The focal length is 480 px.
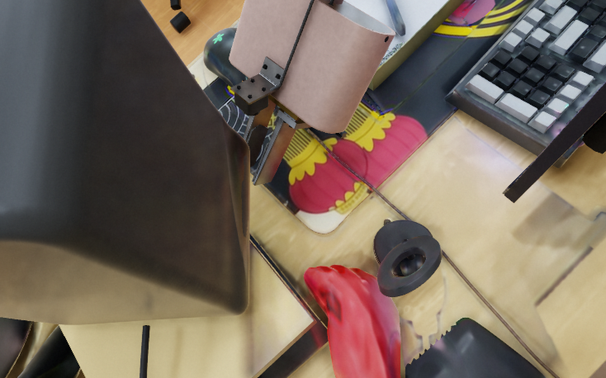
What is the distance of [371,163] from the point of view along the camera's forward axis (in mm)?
550

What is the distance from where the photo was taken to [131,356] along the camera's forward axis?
1.322 ft

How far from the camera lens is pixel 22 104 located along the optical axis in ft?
0.577

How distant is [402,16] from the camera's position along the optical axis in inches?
24.00

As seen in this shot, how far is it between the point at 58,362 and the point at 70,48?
420 millimetres

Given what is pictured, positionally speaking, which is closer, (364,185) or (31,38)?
(31,38)

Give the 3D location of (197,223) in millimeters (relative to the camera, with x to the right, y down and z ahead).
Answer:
(-66, 21, 295)

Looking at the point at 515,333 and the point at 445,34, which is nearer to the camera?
the point at 515,333

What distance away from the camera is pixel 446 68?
57.5 centimetres

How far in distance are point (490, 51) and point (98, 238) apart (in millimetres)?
492

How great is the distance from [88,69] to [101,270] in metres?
0.088

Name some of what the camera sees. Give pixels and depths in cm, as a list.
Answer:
- patterned desk mat (366, 146): 55.8 cm
- red tapered pouch (364, 318): 45.6 cm
- black webcam mount (409, 240): 45.8 cm

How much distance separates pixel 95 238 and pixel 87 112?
5.1 centimetres

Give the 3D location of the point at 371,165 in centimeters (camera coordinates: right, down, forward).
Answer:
(7.6, -2.6, 54.9)

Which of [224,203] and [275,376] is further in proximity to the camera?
[275,376]

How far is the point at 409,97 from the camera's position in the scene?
0.570 metres

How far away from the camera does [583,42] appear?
51.7cm

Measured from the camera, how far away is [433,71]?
57.7 centimetres
